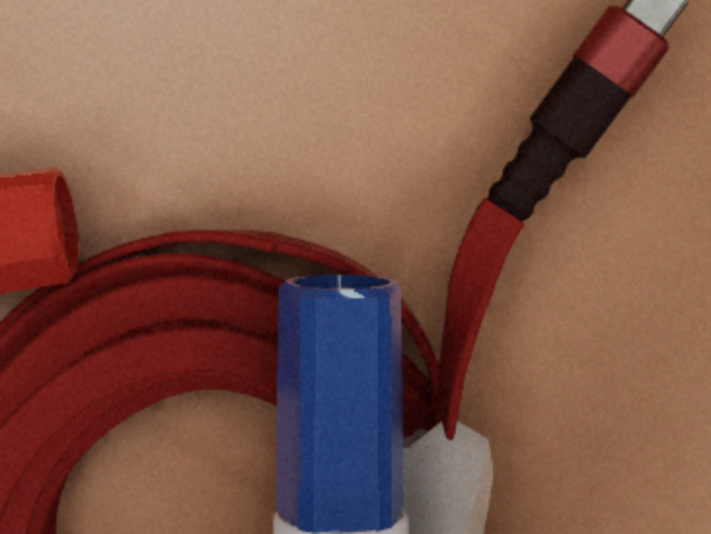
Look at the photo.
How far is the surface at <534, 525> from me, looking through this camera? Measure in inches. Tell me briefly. Somewhere near 8.0 inches.
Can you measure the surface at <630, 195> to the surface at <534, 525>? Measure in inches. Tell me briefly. Estimated: 2.0 inches.
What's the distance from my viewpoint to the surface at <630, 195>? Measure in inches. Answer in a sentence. The depth is 7.6 inches.
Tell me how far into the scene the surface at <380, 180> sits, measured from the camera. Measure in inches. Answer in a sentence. It's about 7.5 inches away.
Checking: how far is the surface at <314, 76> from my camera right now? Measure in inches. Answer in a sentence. It's about 7.4 inches away.
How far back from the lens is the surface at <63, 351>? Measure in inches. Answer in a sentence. I'd say 7.2 inches.
